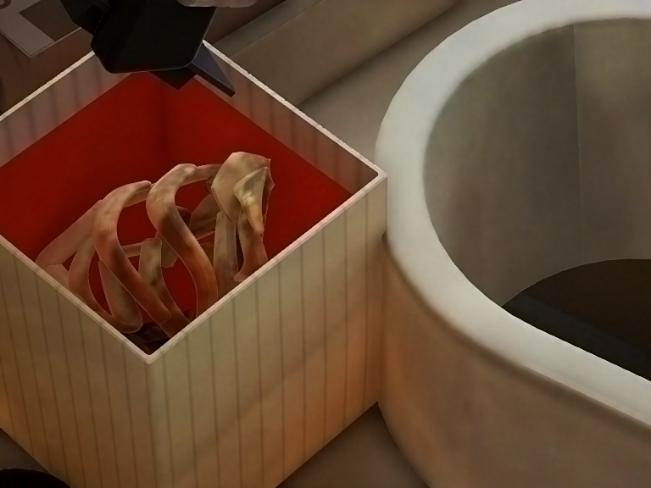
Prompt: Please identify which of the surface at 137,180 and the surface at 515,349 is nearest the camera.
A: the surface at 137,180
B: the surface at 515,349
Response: B: the surface at 515,349

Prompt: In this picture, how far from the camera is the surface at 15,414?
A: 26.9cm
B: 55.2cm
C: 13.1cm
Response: B: 55.2cm

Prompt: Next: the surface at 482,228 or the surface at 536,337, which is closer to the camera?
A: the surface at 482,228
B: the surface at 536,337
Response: B: the surface at 536,337

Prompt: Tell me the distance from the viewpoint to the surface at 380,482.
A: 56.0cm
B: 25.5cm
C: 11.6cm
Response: A: 56.0cm

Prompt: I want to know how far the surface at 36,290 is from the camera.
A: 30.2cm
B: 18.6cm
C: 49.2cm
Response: C: 49.2cm

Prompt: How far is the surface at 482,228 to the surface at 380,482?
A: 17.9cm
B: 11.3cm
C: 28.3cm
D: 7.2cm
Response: D: 7.2cm

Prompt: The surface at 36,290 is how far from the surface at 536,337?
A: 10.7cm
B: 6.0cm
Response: A: 10.7cm

